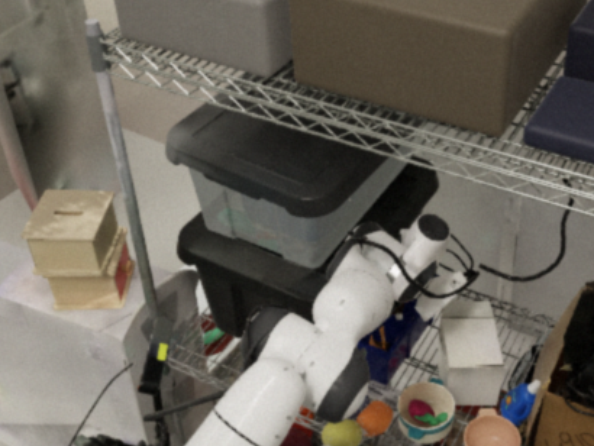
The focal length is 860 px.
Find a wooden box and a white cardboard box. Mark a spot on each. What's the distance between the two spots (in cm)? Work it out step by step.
Wooden box: pixel (90, 228), depth: about 194.0 cm
White cardboard box: pixel (458, 367), depth: about 183.6 cm
Difference across the image: about 87.2 cm
Depth difference = 194.0 - 183.6 = 10.4 cm
Total distance = sqrt(difference across the image^2 + depth difference^2) = sqrt(87.2^2 + 10.4^2) = 87.8 cm
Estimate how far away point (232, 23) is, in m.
1.439
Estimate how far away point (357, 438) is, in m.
1.812
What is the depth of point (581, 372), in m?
1.763
